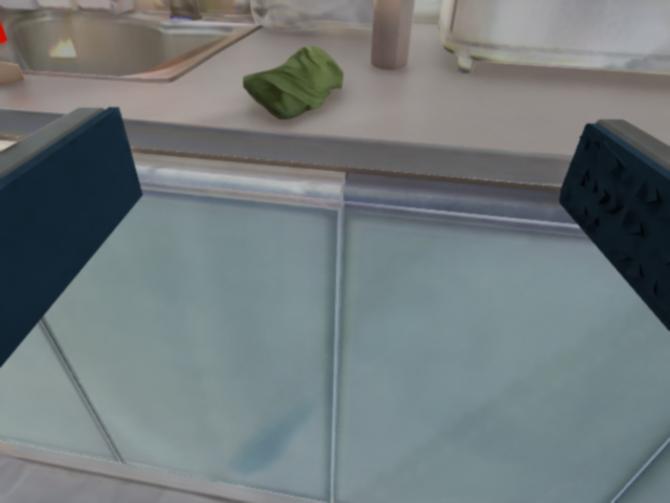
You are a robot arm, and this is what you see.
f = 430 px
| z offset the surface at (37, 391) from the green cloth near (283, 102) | 13 inches. |
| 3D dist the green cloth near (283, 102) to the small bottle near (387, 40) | 7 inches. |
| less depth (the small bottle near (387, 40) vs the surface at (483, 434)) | The small bottle near (387, 40). |
